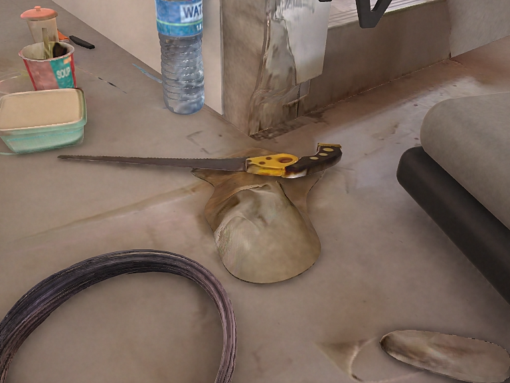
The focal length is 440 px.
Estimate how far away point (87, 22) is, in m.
1.39
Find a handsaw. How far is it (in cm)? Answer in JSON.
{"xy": [321, 161], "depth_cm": 75.5}
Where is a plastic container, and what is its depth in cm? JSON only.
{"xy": [51, 139], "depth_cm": 81.4}
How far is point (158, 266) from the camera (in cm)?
58.5
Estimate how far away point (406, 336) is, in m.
0.52
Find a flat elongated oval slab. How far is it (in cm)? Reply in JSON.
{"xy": [461, 364], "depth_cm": 49.4}
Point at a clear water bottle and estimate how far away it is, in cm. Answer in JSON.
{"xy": [177, 40], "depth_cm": 84.6}
